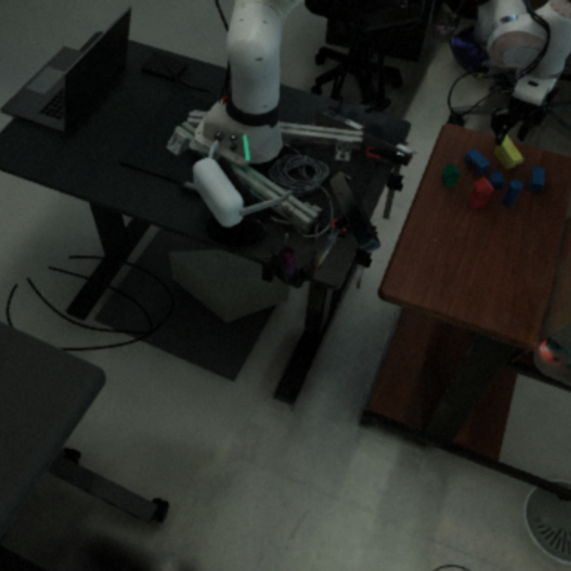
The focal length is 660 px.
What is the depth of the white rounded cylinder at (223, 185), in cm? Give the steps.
Physical size ≈ 18.3 cm
Endpoints: (193, 165), (259, 209)
Apparent size = √((259 − 193)² + (209 − 165)²) = 79 px
Distance from the camera = focal length × physical size ÷ apparent size = 660 × 18.3 ÷ 79 = 152.9 cm
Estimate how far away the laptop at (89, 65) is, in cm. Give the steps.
Physical size ≈ 36.8 cm
Endpoints: (32, 123), (129, 26)
Apparent size = √((129 − 32)² + (123 − 26)²) = 137 px
Distance from the camera = focal length × physical size ÷ apparent size = 660 × 36.8 ÷ 137 = 177.3 cm
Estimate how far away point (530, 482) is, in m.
1.912
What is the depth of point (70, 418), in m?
1.541
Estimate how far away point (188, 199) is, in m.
1.632
